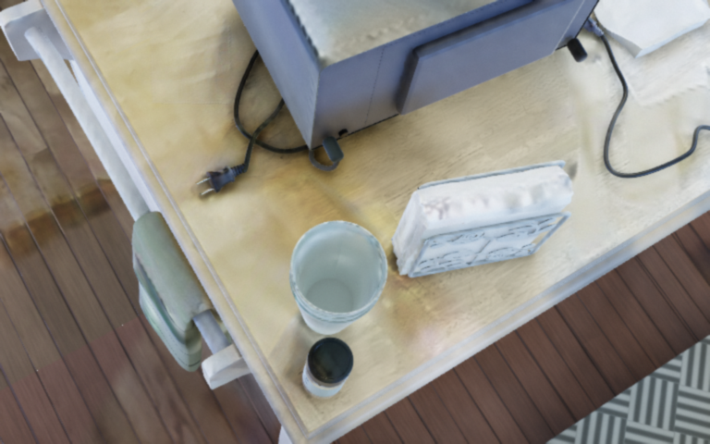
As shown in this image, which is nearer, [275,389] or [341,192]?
[275,389]

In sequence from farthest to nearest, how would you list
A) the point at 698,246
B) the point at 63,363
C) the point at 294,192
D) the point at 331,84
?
the point at 698,246 > the point at 63,363 > the point at 294,192 > the point at 331,84

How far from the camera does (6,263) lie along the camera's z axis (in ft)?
6.011

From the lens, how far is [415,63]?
860 millimetres

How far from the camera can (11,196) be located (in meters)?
1.883

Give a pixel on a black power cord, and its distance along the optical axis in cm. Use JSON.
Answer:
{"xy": [224, 178], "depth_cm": 95.2}

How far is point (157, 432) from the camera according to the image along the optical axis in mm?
1742

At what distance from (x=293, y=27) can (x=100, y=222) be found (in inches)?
46.77

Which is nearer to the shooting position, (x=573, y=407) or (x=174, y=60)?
(x=174, y=60)

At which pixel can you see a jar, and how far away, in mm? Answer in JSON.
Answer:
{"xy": [326, 374], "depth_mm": 804}

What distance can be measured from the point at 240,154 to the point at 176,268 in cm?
15.9

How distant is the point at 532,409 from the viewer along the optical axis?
1.830 metres

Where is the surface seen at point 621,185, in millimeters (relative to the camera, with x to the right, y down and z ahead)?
(318, -44, 1017)

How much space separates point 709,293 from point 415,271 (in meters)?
1.262

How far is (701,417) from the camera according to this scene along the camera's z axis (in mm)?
1851

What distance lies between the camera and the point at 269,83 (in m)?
1.018

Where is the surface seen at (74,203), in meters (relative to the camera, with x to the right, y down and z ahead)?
(-0.621, -0.040, 1.890)

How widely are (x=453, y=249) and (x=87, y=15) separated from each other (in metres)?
0.523

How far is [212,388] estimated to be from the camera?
102.2 cm
